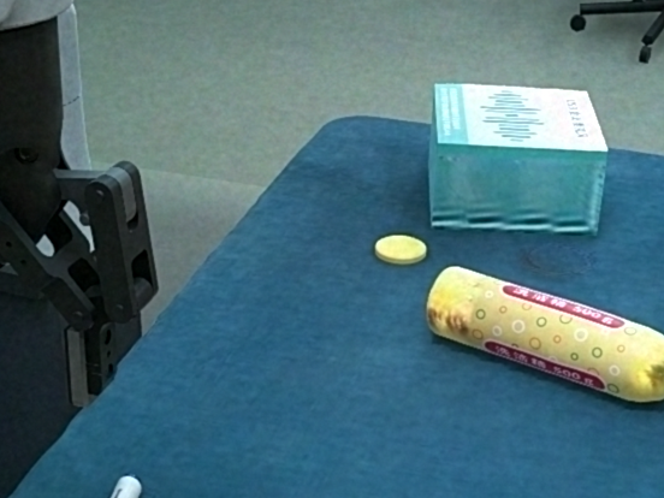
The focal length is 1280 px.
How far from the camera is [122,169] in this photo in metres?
0.50

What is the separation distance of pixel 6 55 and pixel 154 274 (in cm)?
10.6

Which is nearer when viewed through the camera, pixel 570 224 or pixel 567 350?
pixel 567 350

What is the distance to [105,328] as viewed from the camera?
0.52 meters

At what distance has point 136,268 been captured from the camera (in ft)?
1.70

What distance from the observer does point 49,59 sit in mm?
485

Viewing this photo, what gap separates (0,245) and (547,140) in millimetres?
823

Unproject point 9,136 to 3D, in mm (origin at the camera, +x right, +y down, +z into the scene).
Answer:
(-119, -41, 476)

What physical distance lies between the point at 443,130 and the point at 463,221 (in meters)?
0.09

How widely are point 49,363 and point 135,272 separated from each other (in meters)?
0.69

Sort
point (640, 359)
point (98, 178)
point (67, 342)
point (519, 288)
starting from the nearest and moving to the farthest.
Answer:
point (98, 178) < point (67, 342) < point (640, 359) < point (519, 288)

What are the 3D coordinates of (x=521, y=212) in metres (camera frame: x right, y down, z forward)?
(0.187, -0.036, 1.259)

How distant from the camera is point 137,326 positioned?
1.29 m

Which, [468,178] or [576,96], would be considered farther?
[576,96]

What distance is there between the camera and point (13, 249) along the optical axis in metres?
0.50

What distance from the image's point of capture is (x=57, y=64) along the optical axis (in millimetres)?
493

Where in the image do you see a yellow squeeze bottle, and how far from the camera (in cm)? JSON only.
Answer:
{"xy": [620, 348], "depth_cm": 97.6}

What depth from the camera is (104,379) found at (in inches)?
20.77
